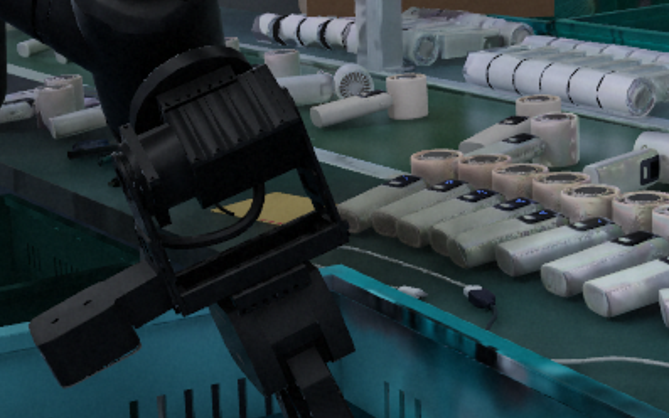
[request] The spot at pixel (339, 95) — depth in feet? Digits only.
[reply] 7.7
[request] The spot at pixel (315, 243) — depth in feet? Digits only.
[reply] 2.8
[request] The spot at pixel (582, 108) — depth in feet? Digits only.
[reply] 7.3
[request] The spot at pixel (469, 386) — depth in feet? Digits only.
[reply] 3.9
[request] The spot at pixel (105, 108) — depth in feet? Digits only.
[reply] 3.0
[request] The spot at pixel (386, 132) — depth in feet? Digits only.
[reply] 7.1
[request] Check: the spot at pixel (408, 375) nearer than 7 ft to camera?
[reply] yes
